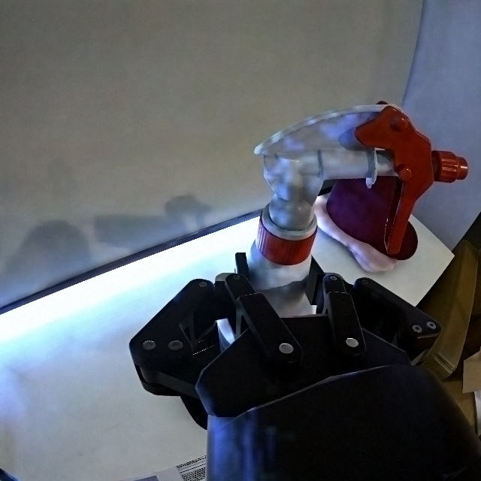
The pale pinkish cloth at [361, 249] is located 0.403 m from the end effector's fingertips.
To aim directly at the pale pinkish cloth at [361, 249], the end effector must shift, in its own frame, down.
